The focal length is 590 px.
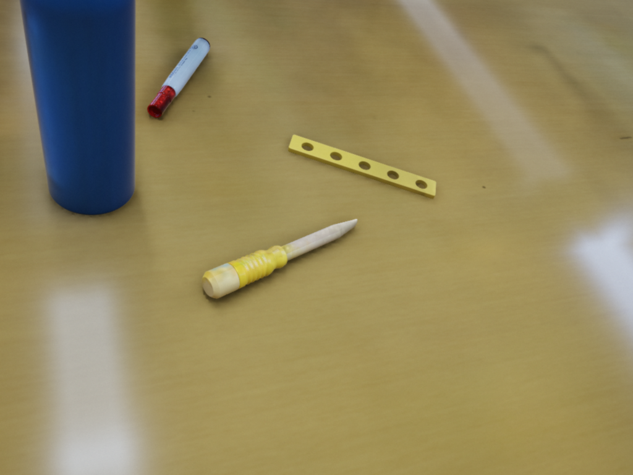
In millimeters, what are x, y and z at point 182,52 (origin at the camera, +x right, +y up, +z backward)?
(-148, 203, -647)

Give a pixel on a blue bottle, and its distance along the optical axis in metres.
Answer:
(84, 147), 0.418 metres

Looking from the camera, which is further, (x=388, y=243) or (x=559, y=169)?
(x=559, y=169)

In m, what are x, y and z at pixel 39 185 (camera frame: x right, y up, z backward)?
(-0.227, 0.042, -0.481)

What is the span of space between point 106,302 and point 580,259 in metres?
0.439

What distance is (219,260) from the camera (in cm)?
47.5

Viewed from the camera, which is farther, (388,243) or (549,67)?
(549,67)

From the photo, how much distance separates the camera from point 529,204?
61.4cm

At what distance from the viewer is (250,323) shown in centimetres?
44.2

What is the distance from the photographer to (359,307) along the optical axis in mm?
476

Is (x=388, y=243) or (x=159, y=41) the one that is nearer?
(x=388, y=243)

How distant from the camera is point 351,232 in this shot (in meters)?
0.528

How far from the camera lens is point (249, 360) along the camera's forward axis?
42.2 cm

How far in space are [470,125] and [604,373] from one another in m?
0.318

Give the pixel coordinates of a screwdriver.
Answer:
(223, 274)

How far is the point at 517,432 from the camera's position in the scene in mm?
435

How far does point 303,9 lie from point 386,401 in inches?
21.54

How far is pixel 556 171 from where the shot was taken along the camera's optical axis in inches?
26.19

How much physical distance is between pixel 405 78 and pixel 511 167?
0.571 ft
